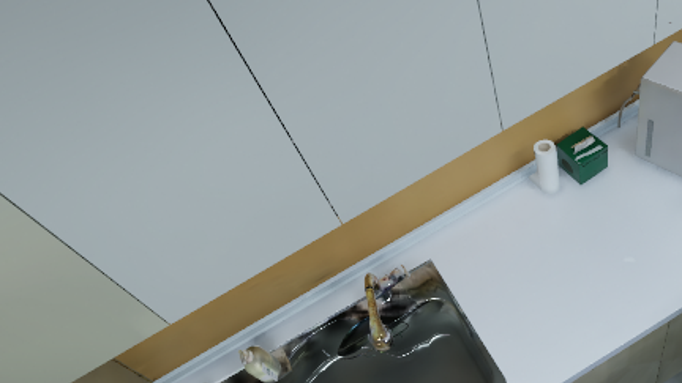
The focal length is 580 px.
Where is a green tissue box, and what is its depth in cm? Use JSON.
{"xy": [580, 166], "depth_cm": 184.5}
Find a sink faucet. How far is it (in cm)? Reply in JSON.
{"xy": [378, 333], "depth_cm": 151.9}
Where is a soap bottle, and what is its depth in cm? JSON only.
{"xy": [259, 361], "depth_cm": 170.9}
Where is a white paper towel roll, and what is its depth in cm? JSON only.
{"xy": [543, 155], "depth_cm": 177.4}
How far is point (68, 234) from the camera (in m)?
0.964
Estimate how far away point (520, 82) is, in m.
1.222
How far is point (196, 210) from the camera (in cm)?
105.2
